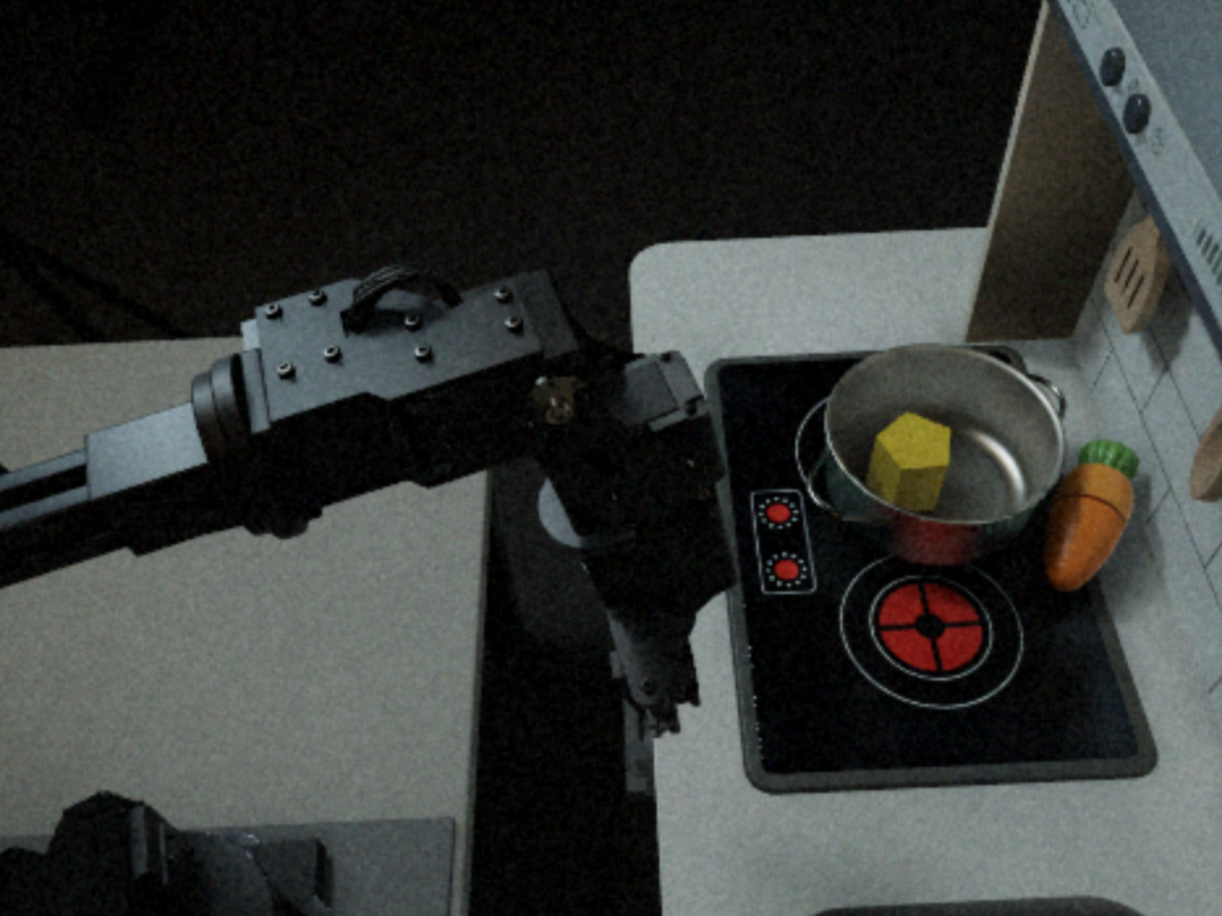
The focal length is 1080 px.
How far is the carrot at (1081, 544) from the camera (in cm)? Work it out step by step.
Real size ~ 4.7 cm
Edge pixels: (1074, 588), (1089, 497)
Size in pixels = sqrt((1089 - 1074)**2 + (588 - 497)**2) = 92 px
Depth = focal length * real size / size in pixels = 1080 * 4.7 / 92 = 55.2 cm
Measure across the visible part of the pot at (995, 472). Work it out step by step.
Real size ~ 11.7 cm
Edge pixels: (824, 416), (1049, 491)
Size in pixels = sqrt((1049 - 824)**2 + (491 - 416)**2) = 237 px
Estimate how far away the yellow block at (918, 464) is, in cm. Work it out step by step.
Real size ~ 3.8 cm
Edge pixels: (874, 449), (945, 473)
Size in pixels = sqrt((945 - 874)**2 + (473 - 449)**2) = 75 px
Depth = focal length * real size / size in pixels = 1080 * 3.8 / 75 = 54.7 cm
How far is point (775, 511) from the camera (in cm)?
59.3
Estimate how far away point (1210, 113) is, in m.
0.321
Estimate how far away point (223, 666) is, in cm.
69.2
